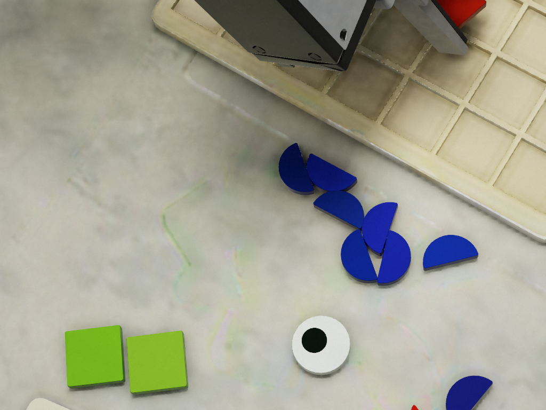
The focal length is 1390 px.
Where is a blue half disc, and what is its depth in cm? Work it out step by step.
Position in the image: (385, 211)
Opposite edges: (368, 248), (384, 202)
Apparent size = sqrt((384 - 368)^2 + (248 - 202)^2) = 49 px
Actual size ≈ 2.2 cm
Distance = focal length * actual size / apparent size = 1390 * 2.2 / 49 = 62.4 cm
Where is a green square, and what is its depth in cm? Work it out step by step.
Position in the image: (163, 364)
Opposite edges: (153, 333), (160, 391)
Apparent size = sqrt((160 - 153)^2 + (391 - 333)^2) = 58 px
Actual size ≈ 2.6 cm
Distance = focal length * actual size / apparent size = 1390 * 2.6 / 58 = 62.3 cm
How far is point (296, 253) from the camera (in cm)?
62.3
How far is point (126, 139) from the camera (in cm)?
64.9
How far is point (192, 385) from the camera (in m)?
0.609
